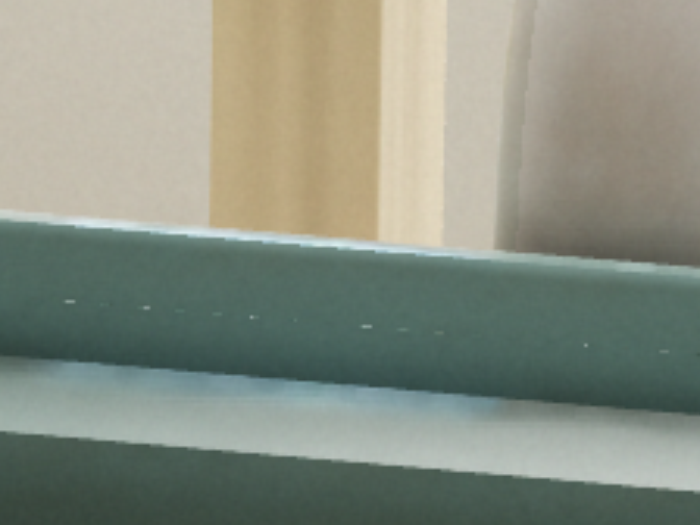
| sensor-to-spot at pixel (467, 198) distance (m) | 1.382 |
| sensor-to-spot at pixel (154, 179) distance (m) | 1.393 |
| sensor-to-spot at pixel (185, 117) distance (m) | 1.443 |
